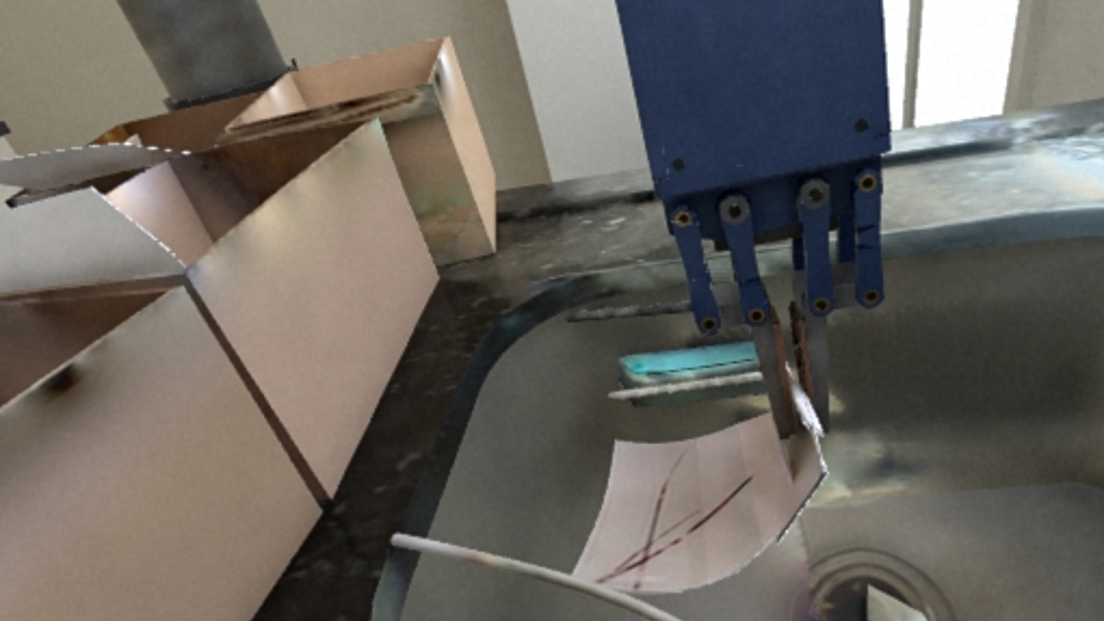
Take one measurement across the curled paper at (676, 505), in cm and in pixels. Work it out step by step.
Physical span ≈ 10.7 cm
Opposite edges: (587, 545), (818, 443)
Apparent span = √((818 − 587)² + (545 − 443)²) = 253 px
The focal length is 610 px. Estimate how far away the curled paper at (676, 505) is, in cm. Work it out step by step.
Depth = focal length × physical span ÷ apparent span = 610 × 10.7 ÷ 253 = 25.8 cm
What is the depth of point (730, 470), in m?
0.280
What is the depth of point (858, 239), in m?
0.221
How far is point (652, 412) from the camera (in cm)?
46.0
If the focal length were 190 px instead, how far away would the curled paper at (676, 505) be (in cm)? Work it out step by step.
Depth = focal length × physical span ÷ apparent span = 190 × 10.7 ÷ 253 = 8.0 cm
